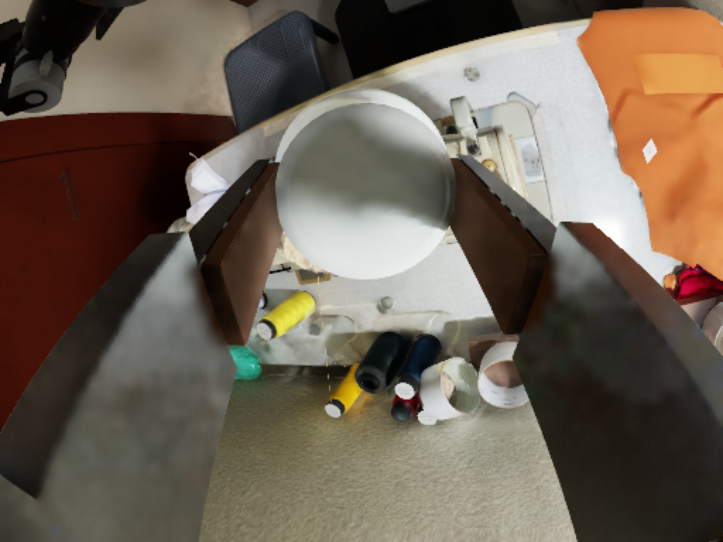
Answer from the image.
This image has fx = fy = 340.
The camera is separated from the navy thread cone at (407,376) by 45.5 centimeters.
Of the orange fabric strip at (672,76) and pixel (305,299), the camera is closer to the orange fabric strip at (672,76).
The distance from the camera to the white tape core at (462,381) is 47.7 centimeters.
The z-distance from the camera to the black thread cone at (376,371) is 48.8 centimeters.
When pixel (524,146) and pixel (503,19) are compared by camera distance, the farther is pixel (503,19).
